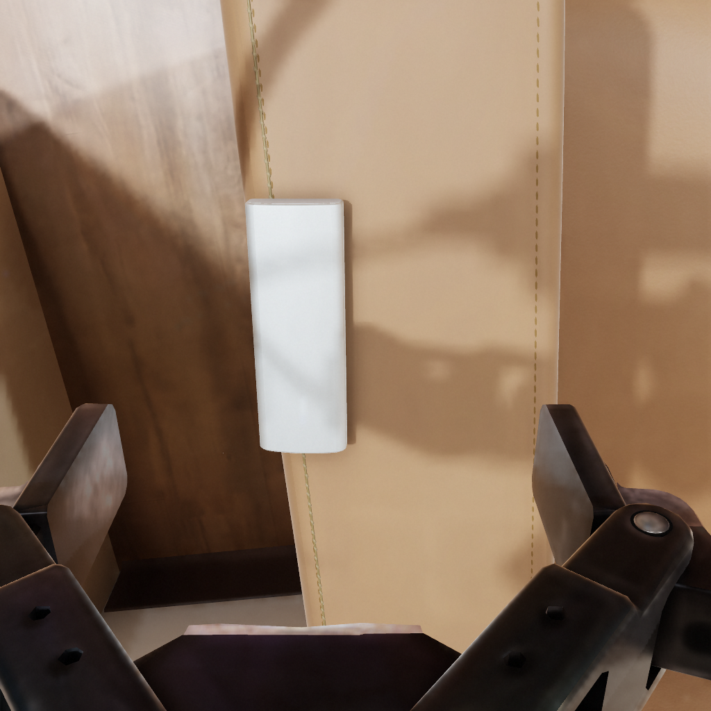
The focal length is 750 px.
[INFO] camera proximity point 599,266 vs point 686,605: Point 686,605.
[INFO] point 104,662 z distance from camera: 7.9 centimeters.
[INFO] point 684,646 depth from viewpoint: 10.9 centimeters.
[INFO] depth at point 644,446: 55.0 centimeters.
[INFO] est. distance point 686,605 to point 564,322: 42.4 centimeters.
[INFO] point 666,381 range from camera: 52.2 centimeters.
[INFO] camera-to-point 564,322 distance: 51.5 centimeters.
